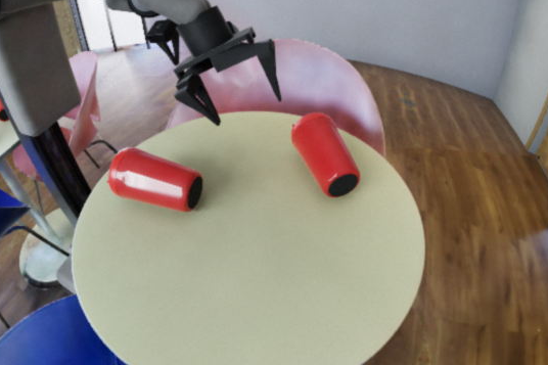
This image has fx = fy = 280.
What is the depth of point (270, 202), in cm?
43.9
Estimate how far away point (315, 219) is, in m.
0.408
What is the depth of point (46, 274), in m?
1.085
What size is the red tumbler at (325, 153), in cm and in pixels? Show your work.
Real span ≈ 13.9 cm
Edges: (305, 121), (350, 192)
Apparent span = √((350 − 305)² + (192 − 121)²) = 84 px
